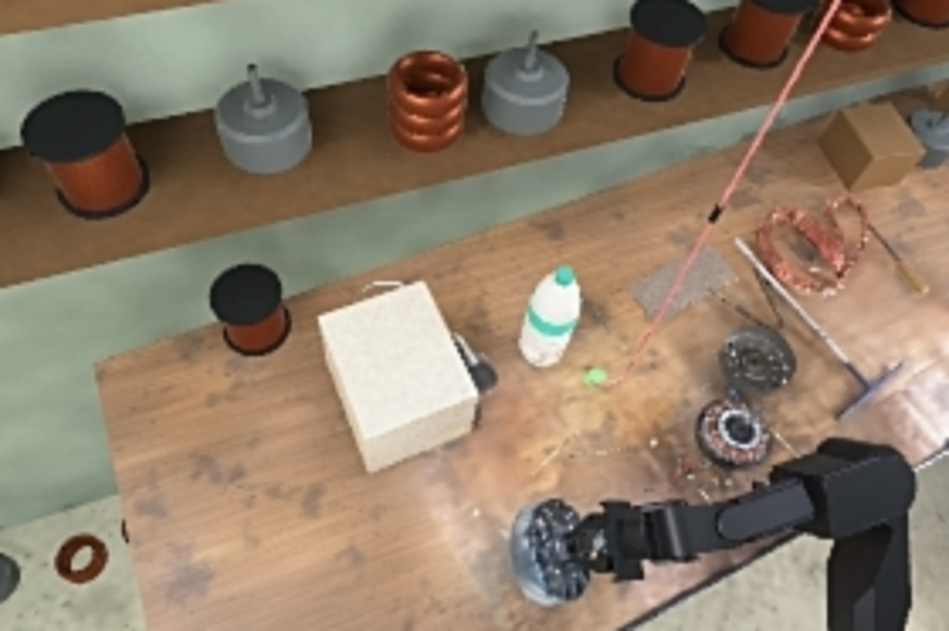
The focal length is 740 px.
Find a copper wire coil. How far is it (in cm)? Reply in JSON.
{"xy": [788, 212], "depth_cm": 168.4}
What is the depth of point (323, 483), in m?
1.284
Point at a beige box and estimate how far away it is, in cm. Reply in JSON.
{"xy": [401, 368], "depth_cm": 123.4}
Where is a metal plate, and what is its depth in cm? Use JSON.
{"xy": [645, 290], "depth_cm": 156.0}
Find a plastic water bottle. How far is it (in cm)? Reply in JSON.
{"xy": [550, 307], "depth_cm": 127.0}
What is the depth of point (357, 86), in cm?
125.8
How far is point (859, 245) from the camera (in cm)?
167.2
